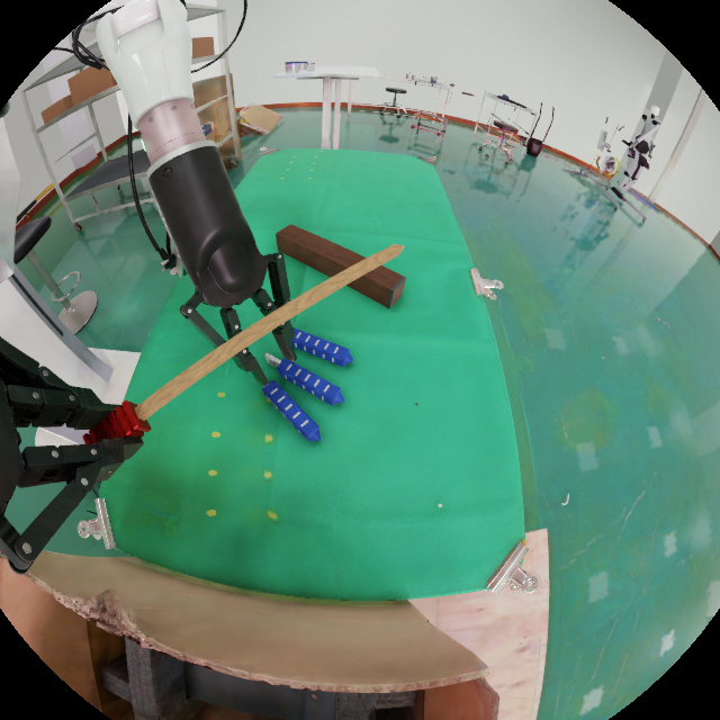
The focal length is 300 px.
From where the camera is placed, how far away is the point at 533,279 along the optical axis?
163.8cm

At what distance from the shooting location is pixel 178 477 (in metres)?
0.323

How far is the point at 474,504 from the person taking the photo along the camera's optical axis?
1.102 ft

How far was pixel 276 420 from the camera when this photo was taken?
0.380 m

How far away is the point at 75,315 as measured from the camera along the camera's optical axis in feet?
3.954

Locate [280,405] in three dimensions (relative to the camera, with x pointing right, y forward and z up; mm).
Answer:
(-100, 368, -57)

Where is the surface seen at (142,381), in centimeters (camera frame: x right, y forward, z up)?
(-34.2, 38.7, -3.4)

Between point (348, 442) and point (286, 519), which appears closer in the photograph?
point (286, 519)

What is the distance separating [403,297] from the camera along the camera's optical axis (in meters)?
0.510

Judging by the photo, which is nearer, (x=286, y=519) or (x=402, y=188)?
(x=286, y=519)

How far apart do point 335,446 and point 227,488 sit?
14.9cm

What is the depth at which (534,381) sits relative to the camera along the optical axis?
1.240 m

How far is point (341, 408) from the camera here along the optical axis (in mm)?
395

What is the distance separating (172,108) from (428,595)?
1.830 ft

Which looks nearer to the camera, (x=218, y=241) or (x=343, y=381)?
(x=218, y=241)

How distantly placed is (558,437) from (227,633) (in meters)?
1.374

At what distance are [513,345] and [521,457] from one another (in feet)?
1.813
